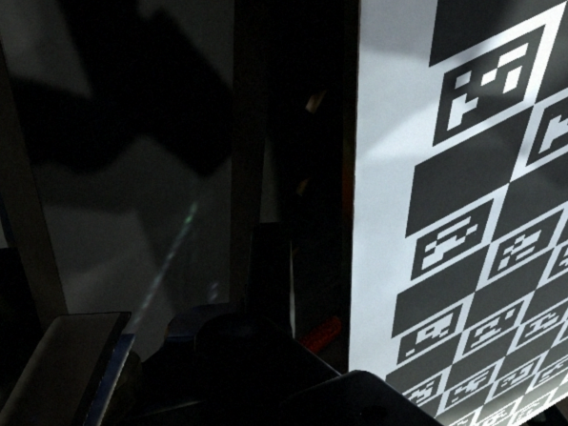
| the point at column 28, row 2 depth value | 11 cm. |
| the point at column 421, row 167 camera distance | 12 cm. |
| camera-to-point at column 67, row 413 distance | 9 cm. |
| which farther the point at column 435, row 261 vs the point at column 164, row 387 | The point at column 435, row 261. |
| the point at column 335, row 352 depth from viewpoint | 25 cm. |
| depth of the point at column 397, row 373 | 19 cm. |
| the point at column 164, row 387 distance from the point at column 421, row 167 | 5 cm. |
